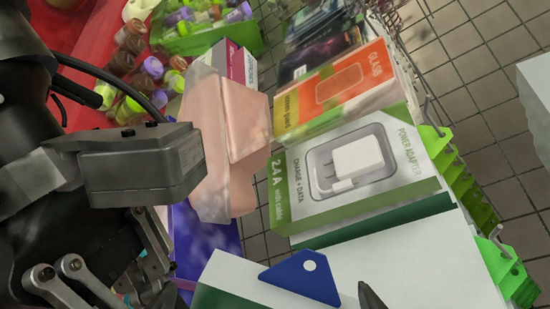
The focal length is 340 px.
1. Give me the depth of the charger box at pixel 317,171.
0.342 metres
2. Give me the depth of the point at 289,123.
0.451 metres
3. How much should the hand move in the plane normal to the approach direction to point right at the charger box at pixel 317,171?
right: 0.046 metres, then down: 0.020 metres
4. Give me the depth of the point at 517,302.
0.349 metres
